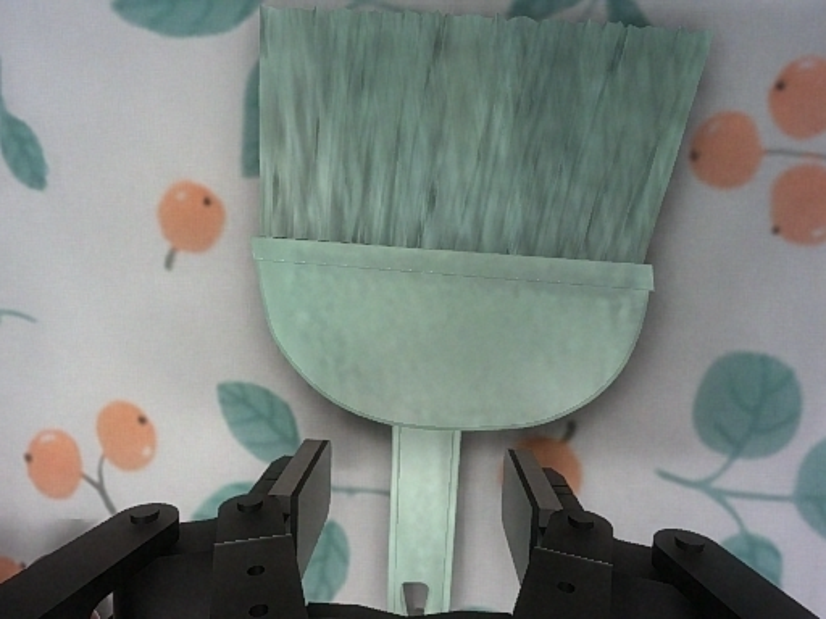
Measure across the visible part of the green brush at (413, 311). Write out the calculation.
Real size ~ 10.5 cm
Edge pixels: (262, 304), (641, 324)
Apparent size = sqrt((641 - 262)**2 + (324 - 304)**2) = 380 px
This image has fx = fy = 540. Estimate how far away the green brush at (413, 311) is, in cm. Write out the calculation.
Depth = focal length * real size / apparent size = 540 * 10.5 / 380 = 14.9 cm
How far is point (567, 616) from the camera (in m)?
0.072
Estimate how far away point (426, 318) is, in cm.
15.2
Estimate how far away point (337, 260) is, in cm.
15.2
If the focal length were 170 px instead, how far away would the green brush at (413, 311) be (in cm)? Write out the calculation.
Depth = focal length * real size / apparent size = 170 * 10.5 / 380 = 4.7 cm
